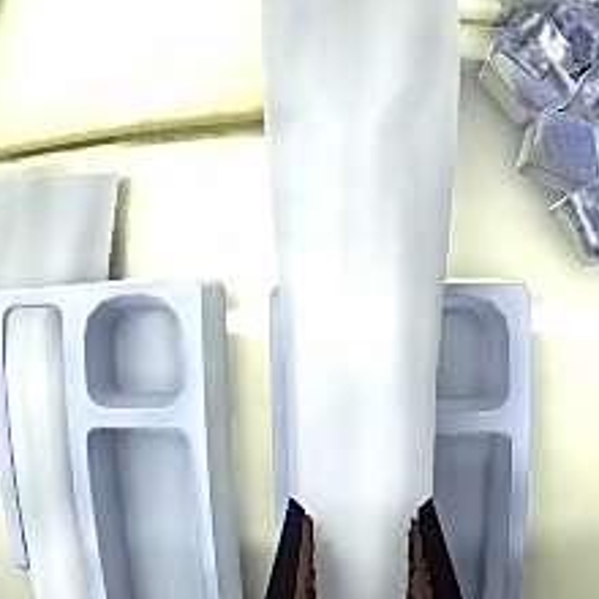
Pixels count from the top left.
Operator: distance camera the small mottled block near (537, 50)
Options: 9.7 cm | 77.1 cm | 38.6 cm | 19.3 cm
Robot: 19.3 cm
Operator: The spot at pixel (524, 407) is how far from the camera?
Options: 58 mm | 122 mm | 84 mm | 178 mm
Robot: 178 mm
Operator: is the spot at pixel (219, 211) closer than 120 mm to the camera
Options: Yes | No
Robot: No
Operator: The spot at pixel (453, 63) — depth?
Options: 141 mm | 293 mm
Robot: 141 mm
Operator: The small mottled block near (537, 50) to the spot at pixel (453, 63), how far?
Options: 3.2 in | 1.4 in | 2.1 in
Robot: 3.2 in
